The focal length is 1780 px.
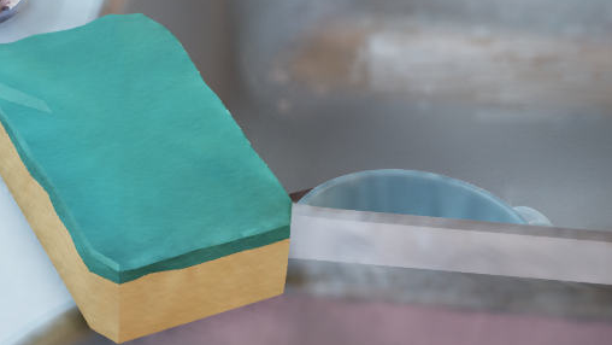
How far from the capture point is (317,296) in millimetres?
459

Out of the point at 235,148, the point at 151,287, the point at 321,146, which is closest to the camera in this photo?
the point at 151,287

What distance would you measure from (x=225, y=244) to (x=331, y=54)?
16.91 inches

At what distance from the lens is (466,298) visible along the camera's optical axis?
45.7 cm

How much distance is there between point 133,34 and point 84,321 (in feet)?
0.301

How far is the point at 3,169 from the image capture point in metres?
0.476

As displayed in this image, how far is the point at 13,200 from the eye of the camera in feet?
1.564

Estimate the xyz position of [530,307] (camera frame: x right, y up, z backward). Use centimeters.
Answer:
(5.8, -3.4, -45.6)

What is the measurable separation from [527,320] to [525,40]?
16.11 inches

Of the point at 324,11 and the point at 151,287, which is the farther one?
the point at 324,11

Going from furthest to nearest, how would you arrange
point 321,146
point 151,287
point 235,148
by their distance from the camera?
point 321,146, point 235,148, point 151,287

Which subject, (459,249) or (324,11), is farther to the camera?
(324,11)

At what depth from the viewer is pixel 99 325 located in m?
0.433

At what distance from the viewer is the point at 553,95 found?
0.847 metres

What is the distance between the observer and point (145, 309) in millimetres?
430

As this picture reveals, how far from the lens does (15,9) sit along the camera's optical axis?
545 millimetres

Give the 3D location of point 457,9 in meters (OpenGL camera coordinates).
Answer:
(0.072, 0.078, -0.849)

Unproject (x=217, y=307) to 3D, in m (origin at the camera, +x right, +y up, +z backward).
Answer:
(-0.022, -0.033, -0.442)

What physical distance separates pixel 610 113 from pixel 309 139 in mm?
145

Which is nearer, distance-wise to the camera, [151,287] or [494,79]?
[151,287]

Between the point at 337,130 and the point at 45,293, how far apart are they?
0.392 m

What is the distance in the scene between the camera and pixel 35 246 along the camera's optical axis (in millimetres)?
462

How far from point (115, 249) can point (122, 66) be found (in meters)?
0.075
